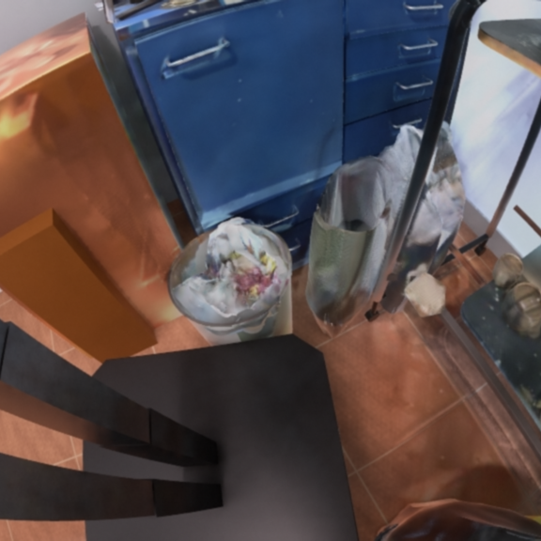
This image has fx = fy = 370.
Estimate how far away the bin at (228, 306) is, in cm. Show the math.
Physical span ≈ 29.3 cm
Edge pixels: (168, 291), (291, 270)
Span in pixels = sqrt((291 - 168)^2 + (291 - 270)^2) = 125 px
Depth = focal length * physical span / span in pixels = 370 * 29.3 / 125 = 86.7 cm
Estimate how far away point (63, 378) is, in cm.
27.0
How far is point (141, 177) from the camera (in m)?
0.740
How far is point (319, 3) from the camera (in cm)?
55.9
